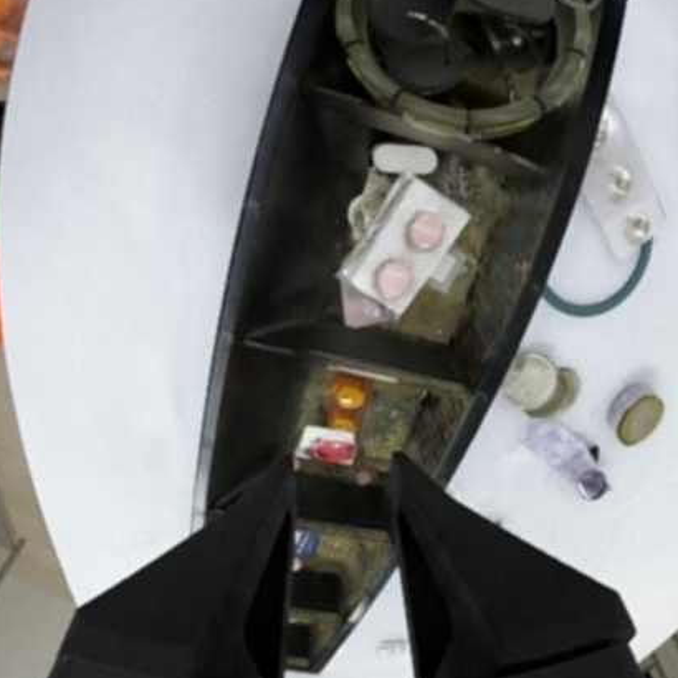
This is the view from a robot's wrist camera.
Is the surface at column 245, row 435 nearer to the camera than the white pill at column 386, row 161, or the other way round?
the white pill at column 386, row 161

Distance between the white blister strip at column 392, row 278 and the white pill at column 386, row 161 please
~0.036 meters

how far away is the white blister strip at column 392, row 278 from the camera in this shot
~0.129 meters

How much distance lies between the surface at column 245, row 435 and the surface at column 525, row 103, point to point?
~0.135 meters

